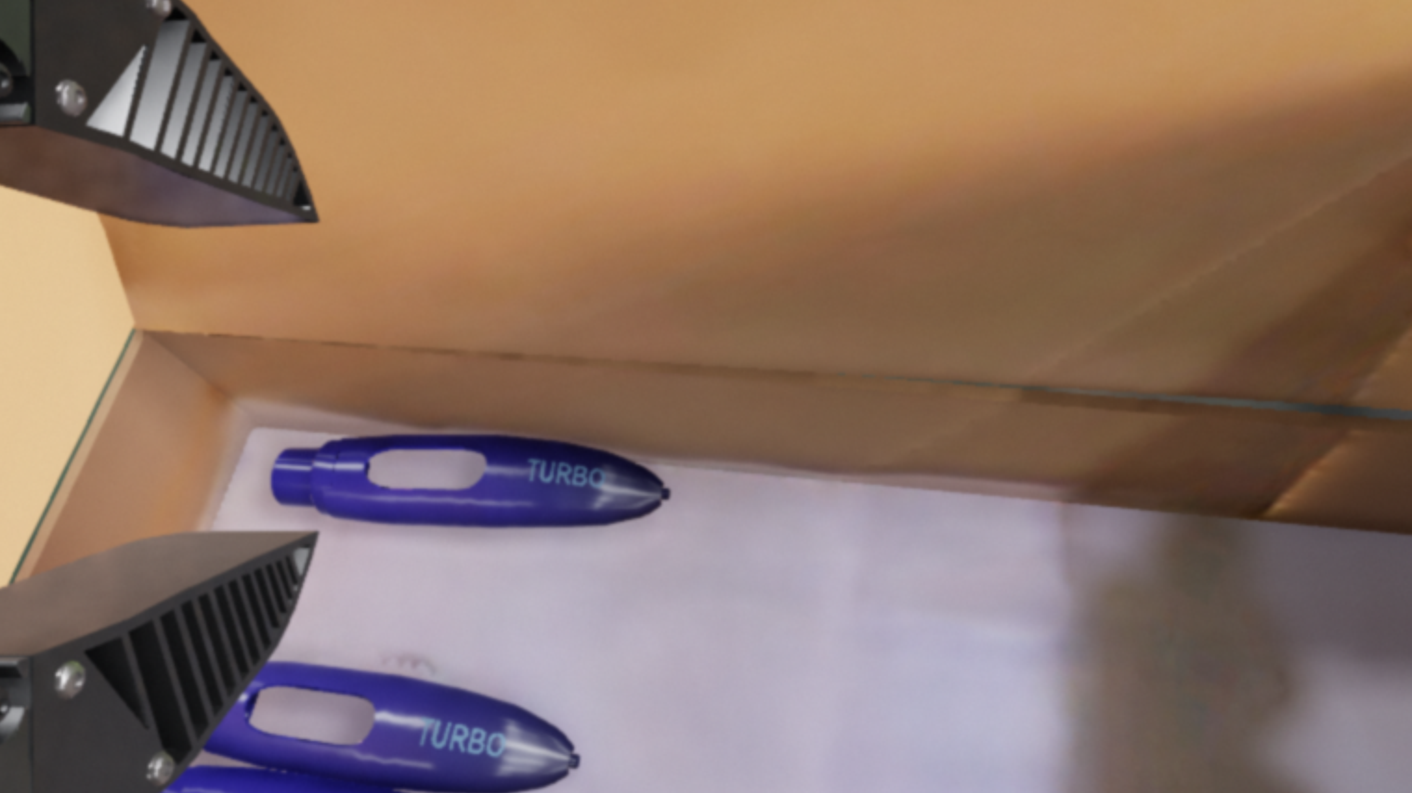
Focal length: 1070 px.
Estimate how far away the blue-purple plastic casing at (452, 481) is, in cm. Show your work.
Real span ≈ 16.0 cm
Edge pixels: (271, 481), (663, 481)
Apparent span = 663 − 271 = 392 px
Depth = focal length × real span / apparent span = 1070 × 16.0 / 392 = 43.7 cm
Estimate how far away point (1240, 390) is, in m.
0.343
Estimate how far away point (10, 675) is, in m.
0.111
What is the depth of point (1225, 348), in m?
0.325
